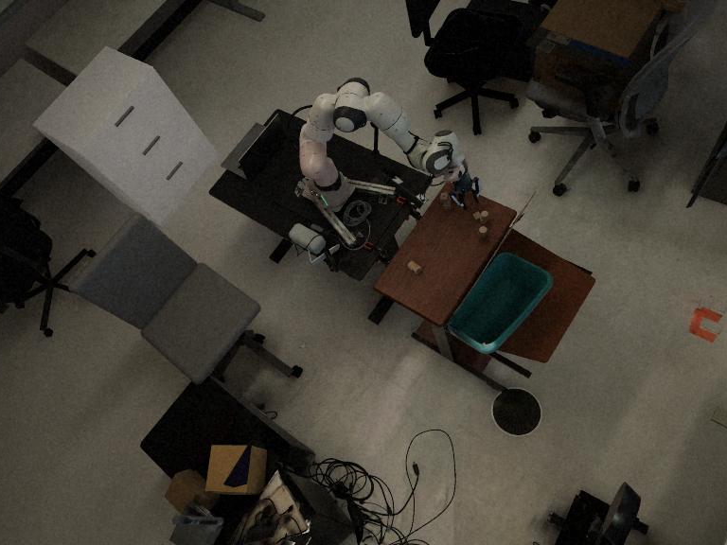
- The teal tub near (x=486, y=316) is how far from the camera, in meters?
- 2.31 m.
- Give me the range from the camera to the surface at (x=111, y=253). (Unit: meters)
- 2.44 m.
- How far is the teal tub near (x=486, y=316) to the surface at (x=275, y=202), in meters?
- 1.14 m.
